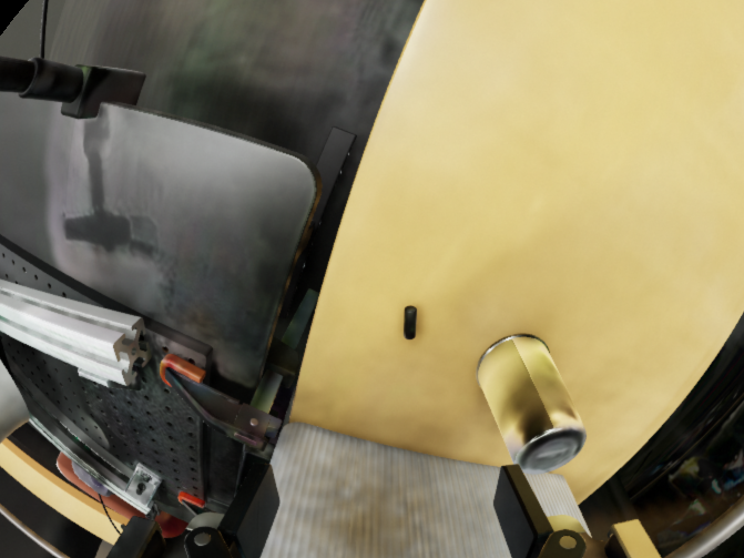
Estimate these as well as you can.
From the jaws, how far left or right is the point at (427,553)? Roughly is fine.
3cm right
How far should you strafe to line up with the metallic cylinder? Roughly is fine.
9cm right
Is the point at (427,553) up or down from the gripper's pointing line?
down
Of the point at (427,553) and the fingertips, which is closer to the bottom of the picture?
the point at (427,553)
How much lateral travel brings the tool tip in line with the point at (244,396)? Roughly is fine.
12cm left
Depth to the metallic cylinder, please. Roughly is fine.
19cm
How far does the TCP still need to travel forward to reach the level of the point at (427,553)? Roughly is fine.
6cm
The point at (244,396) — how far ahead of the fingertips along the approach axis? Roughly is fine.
13cm
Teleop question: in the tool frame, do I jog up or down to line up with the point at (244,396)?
down
